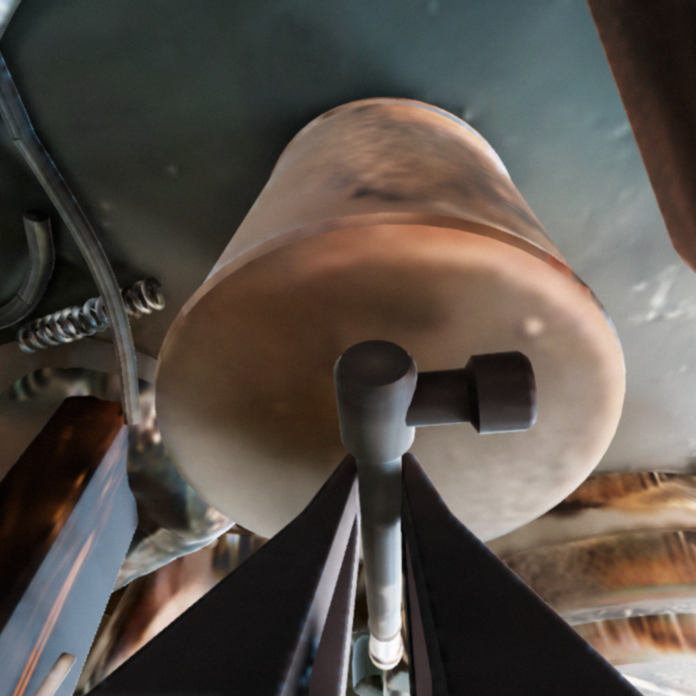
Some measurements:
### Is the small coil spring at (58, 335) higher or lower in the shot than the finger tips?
Higher.

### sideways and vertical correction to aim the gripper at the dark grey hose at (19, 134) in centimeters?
Left 14.7 cm / up 7.5 cm.

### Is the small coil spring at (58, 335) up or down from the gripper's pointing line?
Down.

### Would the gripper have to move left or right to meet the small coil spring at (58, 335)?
Left.

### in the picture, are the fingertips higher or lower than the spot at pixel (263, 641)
Higher.

